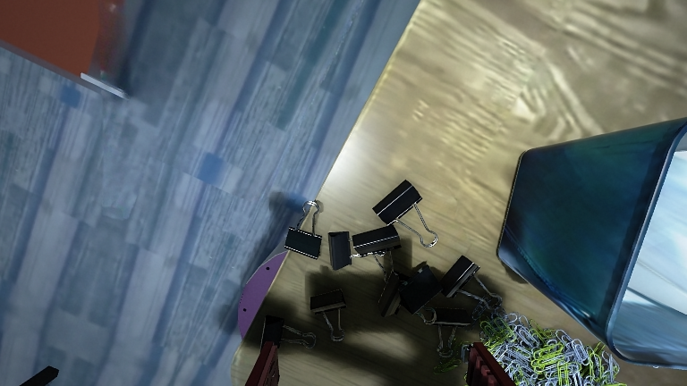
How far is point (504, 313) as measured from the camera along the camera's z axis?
0.198m

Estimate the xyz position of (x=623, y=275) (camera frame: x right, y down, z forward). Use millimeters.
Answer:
(139, 41, 100)

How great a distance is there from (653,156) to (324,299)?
231 millimetres

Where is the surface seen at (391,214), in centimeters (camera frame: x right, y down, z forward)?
(4.4, 2.0, 18.6)

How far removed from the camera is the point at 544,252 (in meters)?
0.144

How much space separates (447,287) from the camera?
19.1 centimetres

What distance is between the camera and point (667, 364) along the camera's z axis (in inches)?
4.14

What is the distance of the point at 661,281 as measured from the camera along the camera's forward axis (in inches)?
6.01

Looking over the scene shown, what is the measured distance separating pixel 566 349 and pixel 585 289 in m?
0.159

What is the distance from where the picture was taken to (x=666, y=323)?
0.134 m

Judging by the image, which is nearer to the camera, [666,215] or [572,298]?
[572,298]

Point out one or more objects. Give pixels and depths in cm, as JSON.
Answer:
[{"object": "binder clip", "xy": [316, 306], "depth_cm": 19.5}]

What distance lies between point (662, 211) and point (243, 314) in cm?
90.0

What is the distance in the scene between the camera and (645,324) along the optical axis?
130mm

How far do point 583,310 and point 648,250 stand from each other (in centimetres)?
11.5

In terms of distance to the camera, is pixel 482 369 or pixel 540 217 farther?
pixel 540 217

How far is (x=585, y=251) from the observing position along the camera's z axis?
118 millimetres

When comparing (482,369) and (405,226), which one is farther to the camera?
(405,226)
